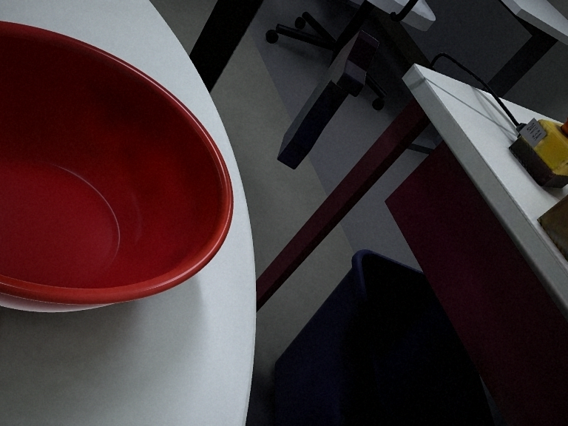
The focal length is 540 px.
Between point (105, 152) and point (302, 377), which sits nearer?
point (105, 152)

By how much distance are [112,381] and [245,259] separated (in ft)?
0.384

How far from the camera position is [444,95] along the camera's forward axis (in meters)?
0.769

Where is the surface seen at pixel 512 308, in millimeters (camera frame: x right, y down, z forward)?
(276, 115, 656)

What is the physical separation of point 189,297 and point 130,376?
58 millimetres

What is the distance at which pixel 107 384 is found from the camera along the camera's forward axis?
236mm

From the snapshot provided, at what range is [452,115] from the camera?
0.735m

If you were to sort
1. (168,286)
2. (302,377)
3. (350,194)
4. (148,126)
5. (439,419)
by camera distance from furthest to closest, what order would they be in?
(302,377)
(439,419)
(350,194)
(148,126)
(168,286)

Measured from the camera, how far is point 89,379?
23.4cm

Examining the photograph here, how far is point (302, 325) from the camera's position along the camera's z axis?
139.7cm

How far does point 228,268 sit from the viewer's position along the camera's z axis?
32.1 cm

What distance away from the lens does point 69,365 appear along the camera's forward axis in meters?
0.233

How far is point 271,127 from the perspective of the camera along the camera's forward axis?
196.1 centimetres

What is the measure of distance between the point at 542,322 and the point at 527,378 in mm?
68

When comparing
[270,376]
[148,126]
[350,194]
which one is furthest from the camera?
[270,376]

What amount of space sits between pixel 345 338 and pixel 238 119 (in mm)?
1074

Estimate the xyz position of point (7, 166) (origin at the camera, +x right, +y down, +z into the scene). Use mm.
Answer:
(-144, -24, 282)

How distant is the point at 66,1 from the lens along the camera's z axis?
0.415 meters

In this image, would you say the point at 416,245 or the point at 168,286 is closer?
the point at 168,286

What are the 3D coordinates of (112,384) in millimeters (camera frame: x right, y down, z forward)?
(-75, 75, 237)

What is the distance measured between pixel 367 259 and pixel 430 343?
227mm

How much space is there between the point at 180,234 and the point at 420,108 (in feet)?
2.002
